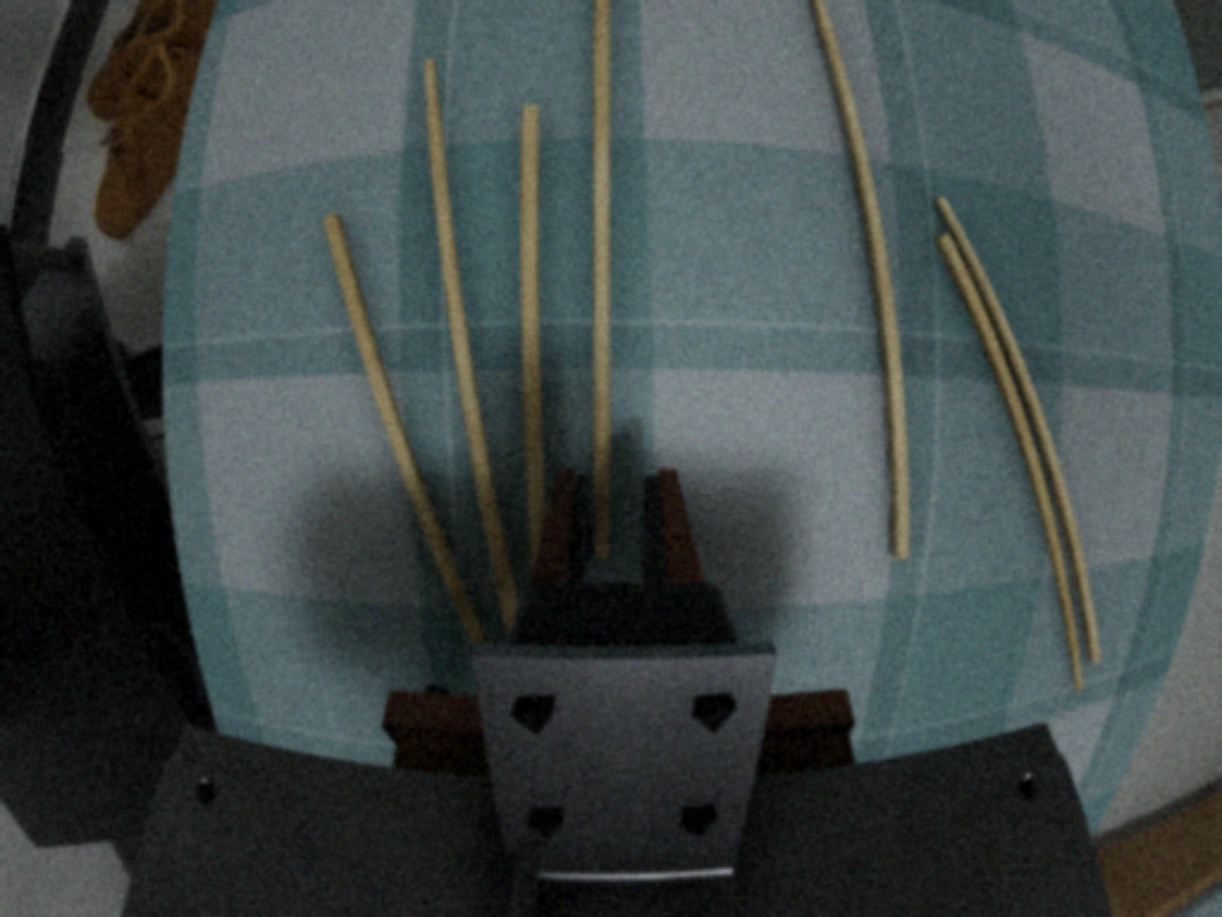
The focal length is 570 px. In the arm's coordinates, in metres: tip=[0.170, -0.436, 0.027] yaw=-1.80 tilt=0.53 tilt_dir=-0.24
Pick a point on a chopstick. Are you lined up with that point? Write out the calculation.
Chopstick: pixel (605, 474)
Going straight down, the gripper lands at: (614, 488)
Offset right in the picture ≈ -0.003 m
Offset up in the picture ≈ 0.004 m
Picture right, in the arm's axes = (cos(yaw), sin(yaw)) = (cos(-1.80), sin(-1.80)) = (-0.227, -0.974)
Picture up, in the arm's axes = (-sin(yaw), cos(yaw)) = (0.974, -0.227)
Move = offset right × picture right + offset up × picture up = -0.003 × (-0.227, -0.974) + 0.004 × (0.974, -0.227) = (0.005, 0.002) m
Target = tip + move = (0.170, -0.436) + (0.005, 0.002) = (0.175, -0.434) m
Length of the move = √(0.005² + 0.002²) = 0.005 m
Lined up (within 0.02 m)? 0.005 < 0.02, so yes
